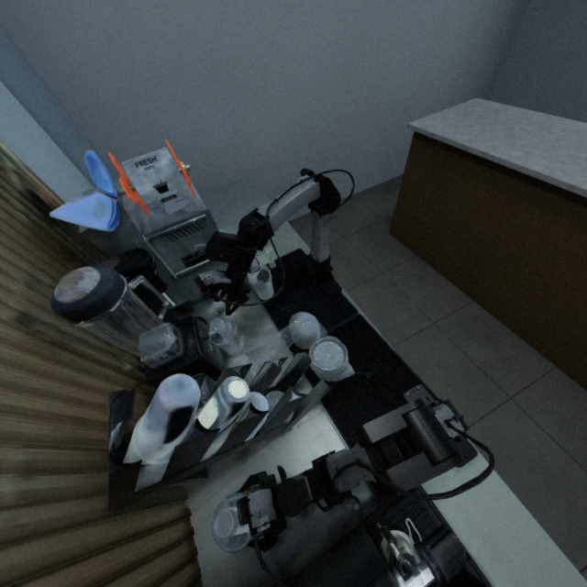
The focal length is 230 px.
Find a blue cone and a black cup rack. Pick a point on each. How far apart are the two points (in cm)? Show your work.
Blue cone: pixel (101, 211), depth: about 58.3 cm
Black cup rack: pixel (124, 476), depth: about 33.0 cm
Gap across the image: about 52.3 cm
Depth gap = 58.3 - 33.0 = 25.3 cm
Total distance = sqrt(gap across the image^2 + depth gap^2) = sqrt(52.3^2 + 25.3^2) = 58.1 cm
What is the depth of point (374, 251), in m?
2.293
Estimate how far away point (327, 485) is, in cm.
49.3
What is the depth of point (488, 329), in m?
1.698
